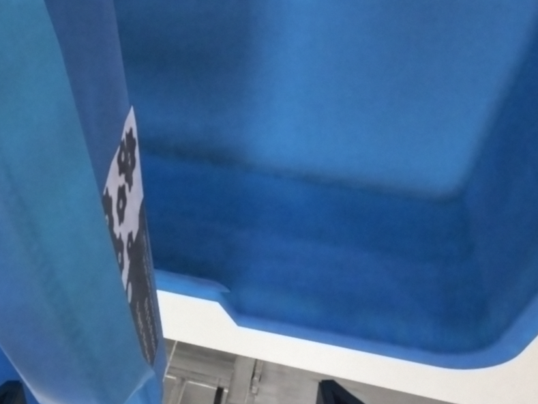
Prompt: Moving forward 10 inches along where it's aimed, does the hand stay short of the spot at 535,391?
Response: no

Prompt: Moving forward 10 inches along where it's aimed, does the hand stay short of the spot at 187,156?
Response: no

Prompt: how far is the spot at 535,391 off the gripper centerline, left or right?
Response: About 9.1 inches right, I think.

